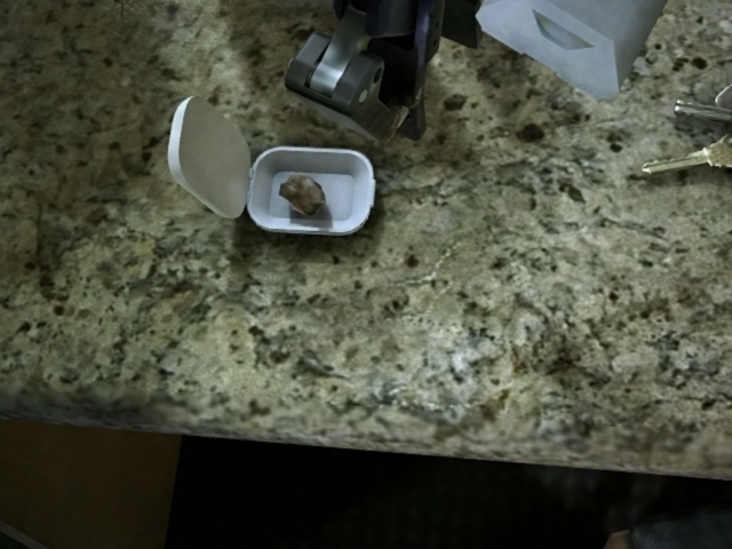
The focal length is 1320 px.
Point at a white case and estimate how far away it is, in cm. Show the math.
Position in the image: (225, 188)
Edge pixels: (169, 142), (370, 211)
Apparent span = sqrt((370 - 169)**2 + (211 - 142)**2) = 213 px
True span ~ 10.3 cm
Distance from the camera = focal length * true span / apparent span = 1320 * 10.3 / 213 = 63.8 cm
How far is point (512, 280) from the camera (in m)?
0.622
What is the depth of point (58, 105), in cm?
67.8
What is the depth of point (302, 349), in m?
0.618
